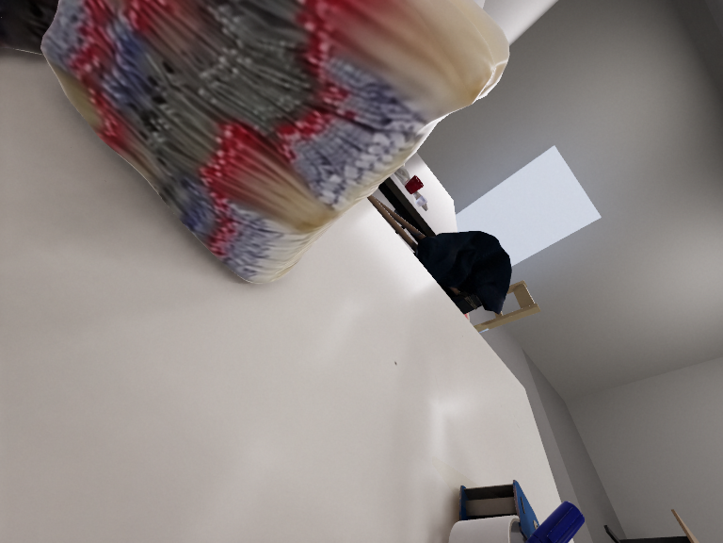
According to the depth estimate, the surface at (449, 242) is 42.8 inches from the camera.
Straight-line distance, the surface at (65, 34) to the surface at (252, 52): 5.0 inches.
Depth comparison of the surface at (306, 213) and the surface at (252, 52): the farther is the surface at (306, 213).
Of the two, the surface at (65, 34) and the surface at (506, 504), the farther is the surface at (506, 504).
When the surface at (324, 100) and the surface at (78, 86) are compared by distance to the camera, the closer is the surface at (324, 100).
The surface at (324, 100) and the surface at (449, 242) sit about 40.2 inches from each other.
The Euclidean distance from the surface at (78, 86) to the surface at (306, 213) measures 6.6 inches.
